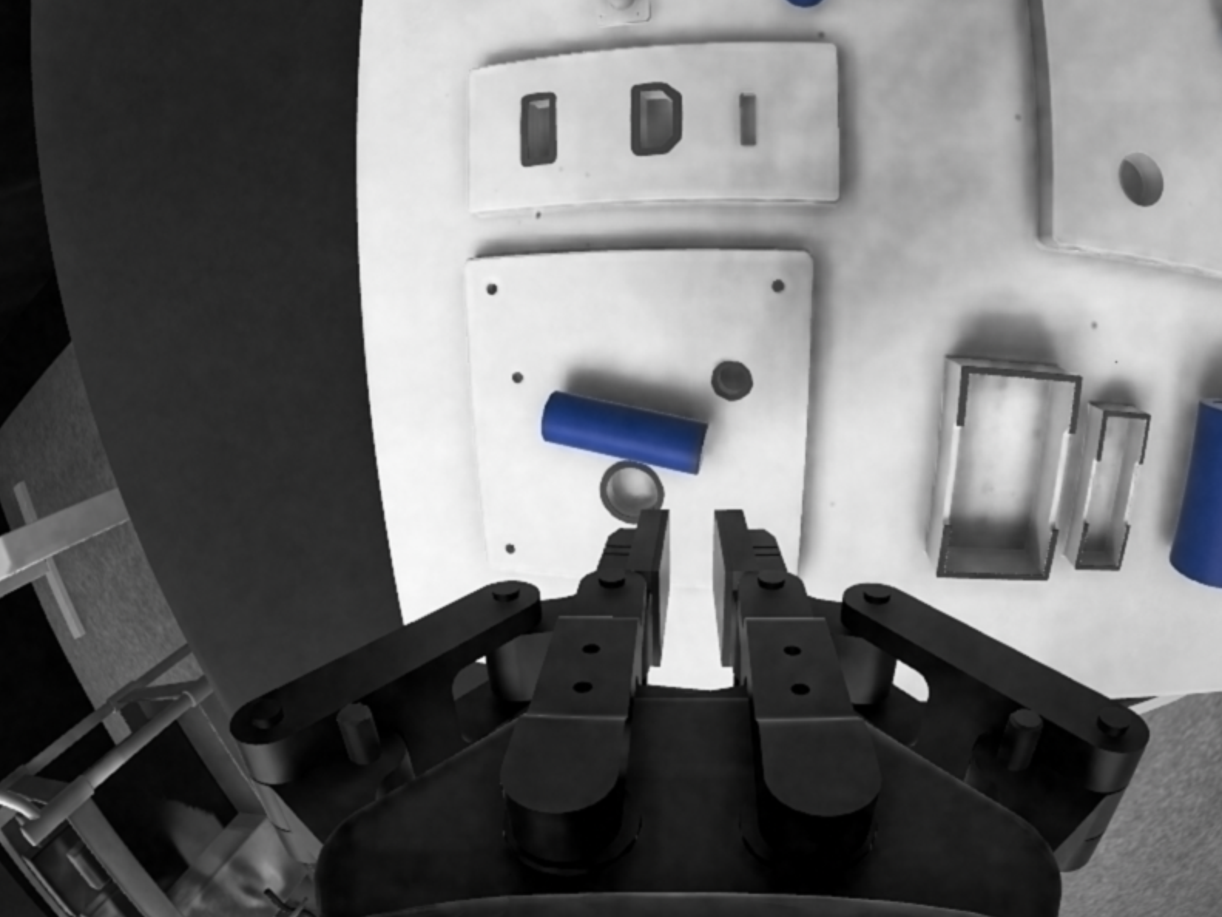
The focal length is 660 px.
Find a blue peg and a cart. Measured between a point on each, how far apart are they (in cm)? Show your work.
Blue peg: pixel (602, 422), depth ~ 19.2 cm
Cart: pixel (204, 785), depth ~ 95.9 cm
Gap across the image ~ 105.0 cm
Depth gap = 95.9 - 19.2 = 76.7 cm
Straight-line distance = sqrt(gap across the image**2 + depth gap**2) = sqrt(105.0**2 + 76.7**2) = 130.0 cm
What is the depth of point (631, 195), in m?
0.18
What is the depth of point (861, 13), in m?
0.16
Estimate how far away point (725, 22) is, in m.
0.17
